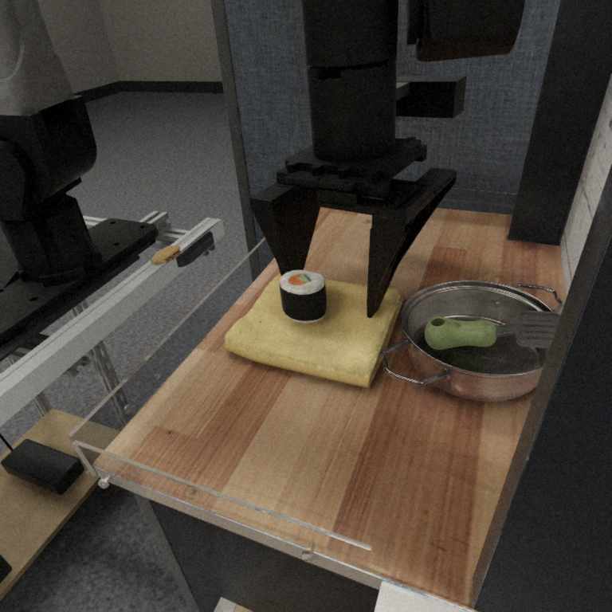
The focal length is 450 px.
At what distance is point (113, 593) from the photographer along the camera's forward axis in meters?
0.755

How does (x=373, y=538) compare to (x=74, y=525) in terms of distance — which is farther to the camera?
(x=74, y=525)

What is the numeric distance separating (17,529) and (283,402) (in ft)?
2.452

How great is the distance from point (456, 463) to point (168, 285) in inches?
55.88

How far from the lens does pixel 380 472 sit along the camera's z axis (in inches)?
9.21

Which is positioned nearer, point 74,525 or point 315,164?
point 315,164

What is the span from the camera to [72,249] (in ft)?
1.277

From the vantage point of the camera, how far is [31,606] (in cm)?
74.6

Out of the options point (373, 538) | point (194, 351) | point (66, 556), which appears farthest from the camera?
point (66, 556)

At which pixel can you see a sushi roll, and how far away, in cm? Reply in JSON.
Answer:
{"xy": [303, 291], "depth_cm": 30.9}

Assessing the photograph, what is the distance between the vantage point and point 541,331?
0.892ft

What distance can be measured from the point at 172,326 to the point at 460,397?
118.3 cm

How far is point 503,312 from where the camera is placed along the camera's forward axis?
0.318 meters

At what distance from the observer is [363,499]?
22.2 centimetres

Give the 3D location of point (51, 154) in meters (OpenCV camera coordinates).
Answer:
(-0.184, -0.110, 0.327)

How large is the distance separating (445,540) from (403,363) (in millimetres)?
116

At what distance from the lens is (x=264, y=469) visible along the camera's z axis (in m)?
0.239

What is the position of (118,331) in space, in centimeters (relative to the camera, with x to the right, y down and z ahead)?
(-55.6, 7.7, 134.2)
